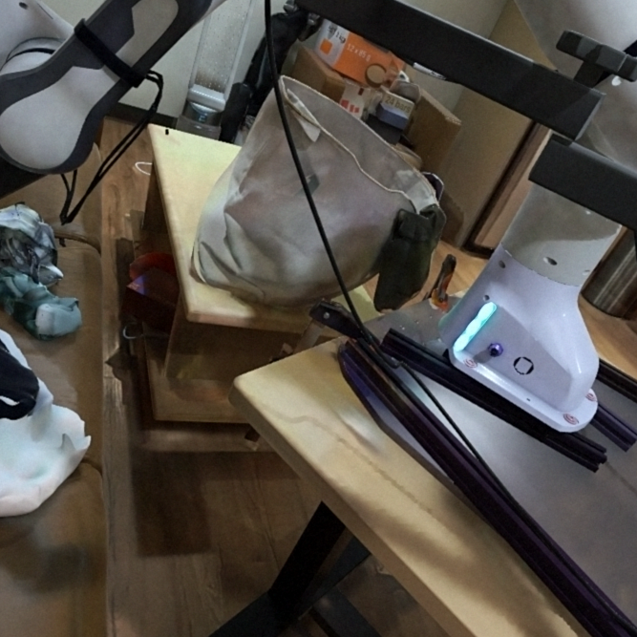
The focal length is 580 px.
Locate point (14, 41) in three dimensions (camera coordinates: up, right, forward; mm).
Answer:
(271, -297, 565)

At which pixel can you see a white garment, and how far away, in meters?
(37,453), 0.746 meters

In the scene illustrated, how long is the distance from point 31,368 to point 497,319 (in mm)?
686

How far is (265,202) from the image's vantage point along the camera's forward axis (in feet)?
4.177

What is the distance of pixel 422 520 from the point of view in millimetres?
555

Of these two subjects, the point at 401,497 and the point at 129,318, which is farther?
the point at 129,318

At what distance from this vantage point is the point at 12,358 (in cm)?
81.5

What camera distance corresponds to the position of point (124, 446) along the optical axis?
1409mm

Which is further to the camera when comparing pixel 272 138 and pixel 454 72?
pixel 272 138

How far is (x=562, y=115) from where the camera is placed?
0.874 feet

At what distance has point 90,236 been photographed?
1261 mm

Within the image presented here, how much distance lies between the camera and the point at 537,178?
28.1cm

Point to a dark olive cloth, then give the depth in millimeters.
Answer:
[415, 251], 1224 millimeters

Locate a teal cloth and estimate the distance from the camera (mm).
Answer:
(27, 302), 948 mm

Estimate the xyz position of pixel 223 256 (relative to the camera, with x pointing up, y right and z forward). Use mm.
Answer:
(138, -210, 1287)

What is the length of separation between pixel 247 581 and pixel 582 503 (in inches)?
32.45

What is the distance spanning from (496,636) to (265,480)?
105.2 centimetres

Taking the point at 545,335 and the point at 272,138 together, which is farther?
the point at 272,138

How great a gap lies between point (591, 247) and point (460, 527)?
33.7 centimetres

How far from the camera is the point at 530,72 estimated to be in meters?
0.267
